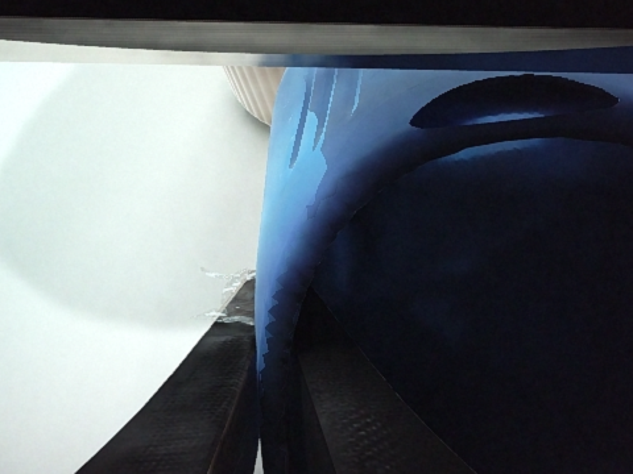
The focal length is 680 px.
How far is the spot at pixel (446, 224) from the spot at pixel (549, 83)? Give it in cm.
7
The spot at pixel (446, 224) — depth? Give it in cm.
16
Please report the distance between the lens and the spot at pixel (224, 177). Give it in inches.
13
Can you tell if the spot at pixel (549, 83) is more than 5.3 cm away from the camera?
yes
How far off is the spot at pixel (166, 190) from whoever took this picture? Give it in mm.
330
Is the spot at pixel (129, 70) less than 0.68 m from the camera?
yes
